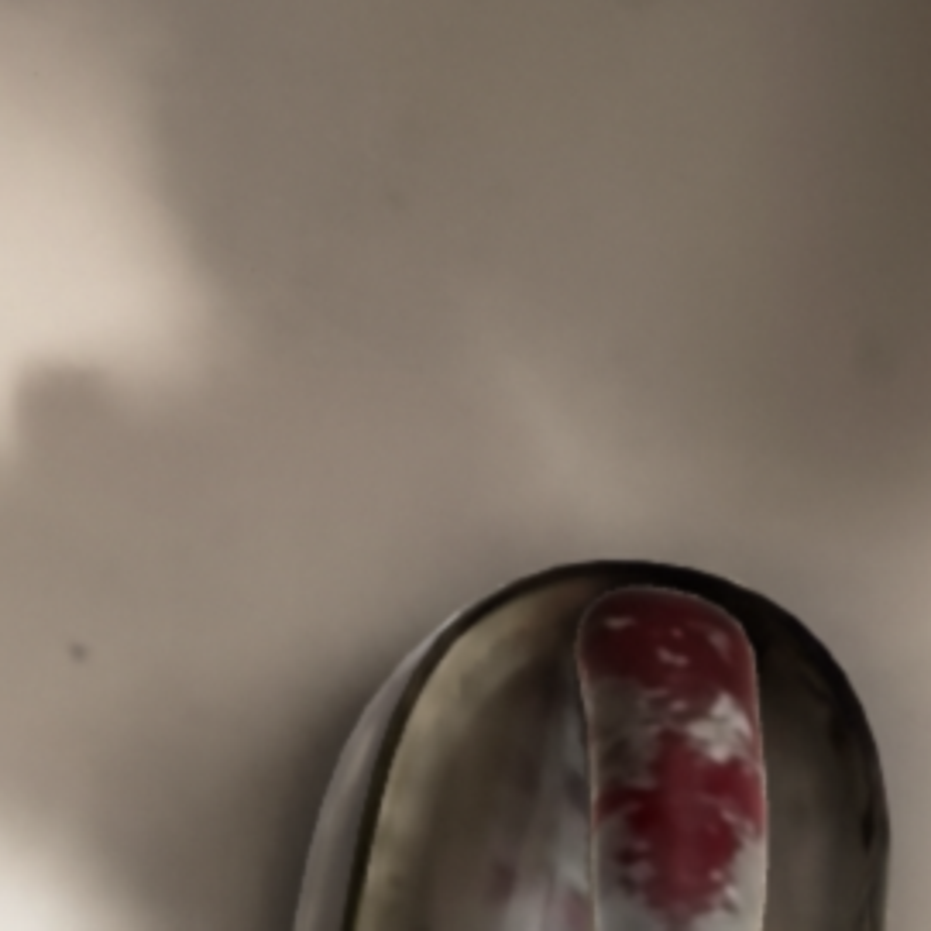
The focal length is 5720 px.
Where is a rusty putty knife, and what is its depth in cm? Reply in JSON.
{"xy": [699, 846], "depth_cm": 80.9}
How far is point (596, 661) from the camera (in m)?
0.84
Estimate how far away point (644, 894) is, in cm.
80.1
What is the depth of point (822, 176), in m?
0.92
